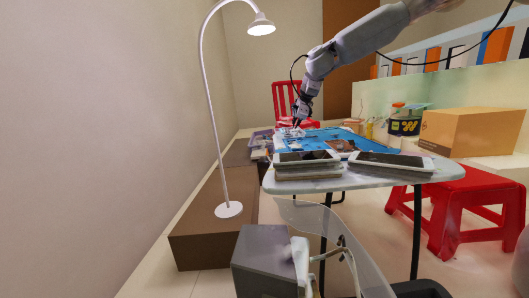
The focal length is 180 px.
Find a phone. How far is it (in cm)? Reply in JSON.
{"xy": [335, 166], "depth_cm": 40.5}
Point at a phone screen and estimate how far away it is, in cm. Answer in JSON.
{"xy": [318, 153], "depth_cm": 43.7}
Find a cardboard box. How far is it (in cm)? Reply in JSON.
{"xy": [473, 129], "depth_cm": 100.1}
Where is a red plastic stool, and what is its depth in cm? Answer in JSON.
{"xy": [452, 194], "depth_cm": 58.7}
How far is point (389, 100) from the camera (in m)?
1.66
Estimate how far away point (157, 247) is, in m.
0.84
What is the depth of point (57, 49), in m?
0.54
